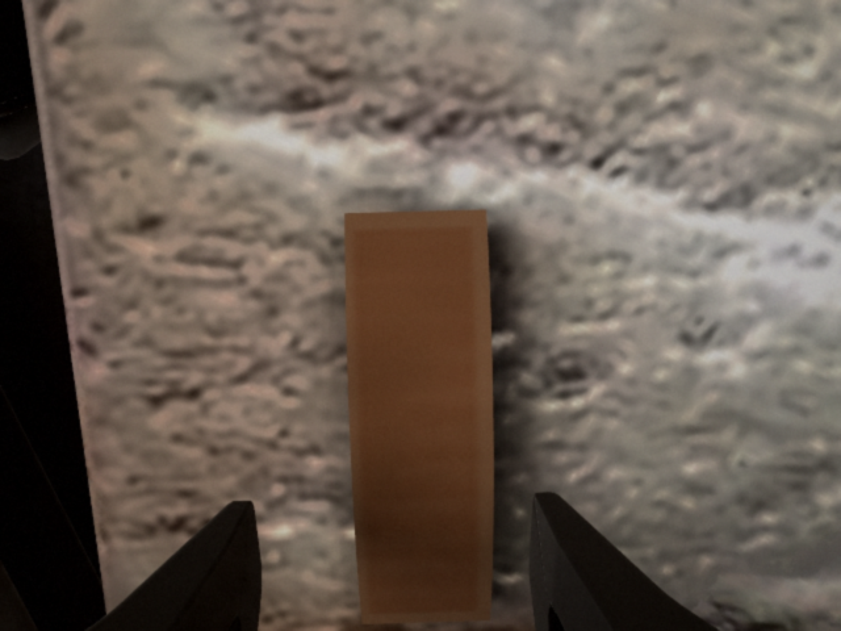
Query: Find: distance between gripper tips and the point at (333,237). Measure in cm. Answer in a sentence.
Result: Measured at the fingertips, my distance to the point at (333,237) is 4.6 centimetres.
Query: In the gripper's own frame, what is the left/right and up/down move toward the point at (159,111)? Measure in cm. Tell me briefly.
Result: It's 3.5 centimetres to the left and 4.7 centimetres up.
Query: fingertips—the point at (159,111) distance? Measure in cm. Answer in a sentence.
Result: From the fingertips, the distance to the point at (159,111) comes to 7.1 centimetres.
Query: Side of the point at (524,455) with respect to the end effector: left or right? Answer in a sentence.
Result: Relative to the end effector, the point at (524,455) falls on the right.
